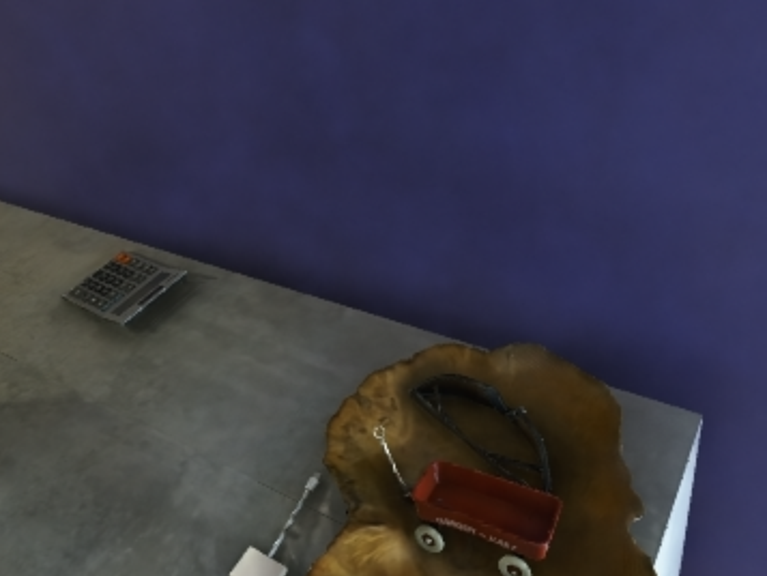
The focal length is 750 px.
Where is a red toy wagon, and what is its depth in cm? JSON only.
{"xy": [518, 521], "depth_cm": 53.6}
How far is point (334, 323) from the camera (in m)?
0.795
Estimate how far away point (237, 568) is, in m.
0.586
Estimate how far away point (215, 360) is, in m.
0.786
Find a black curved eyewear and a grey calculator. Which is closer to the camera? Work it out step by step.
Black curved eyewear: pixel (435, 392), depth ~ 63.0 cm
Grey calculator: pixel (129, 276), depth ~ 91.5 cm
Comparison: 63.0 < 91.5
Answer: black curved eyewear
